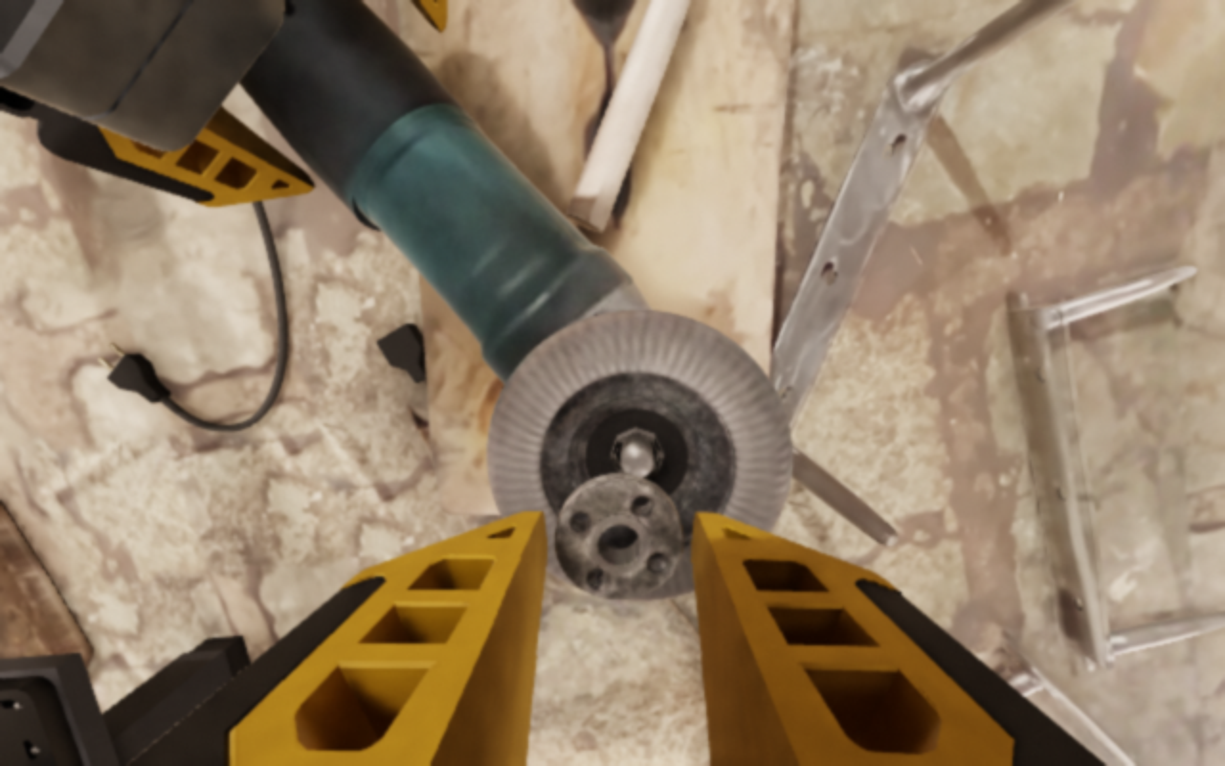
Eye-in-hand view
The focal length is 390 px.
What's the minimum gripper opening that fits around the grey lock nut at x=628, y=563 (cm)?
Somewhere near 3.0 centimetres.
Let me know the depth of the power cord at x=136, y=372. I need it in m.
Estimated at 0.347 metres.
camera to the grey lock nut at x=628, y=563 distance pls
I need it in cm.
The grey lock nut at x=628, y=563 sits about 9.3 centimetres away.
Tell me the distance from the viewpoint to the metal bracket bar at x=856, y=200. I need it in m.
Looks like 0.318 metres.
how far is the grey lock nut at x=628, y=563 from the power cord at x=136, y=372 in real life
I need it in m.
roughly 0.497 metres
